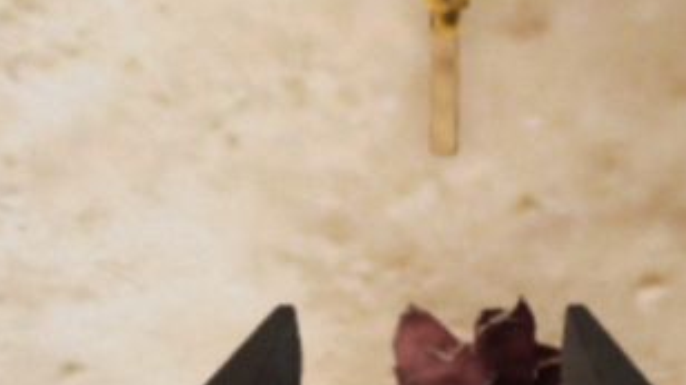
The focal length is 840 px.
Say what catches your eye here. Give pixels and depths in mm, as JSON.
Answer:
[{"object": "dark red cloth rag", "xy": [517, 381], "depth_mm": 340}]

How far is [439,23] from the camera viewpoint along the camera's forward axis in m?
0.277

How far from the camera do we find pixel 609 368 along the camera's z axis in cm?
11.5

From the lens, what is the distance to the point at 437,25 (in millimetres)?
278

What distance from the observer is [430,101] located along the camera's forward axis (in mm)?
297
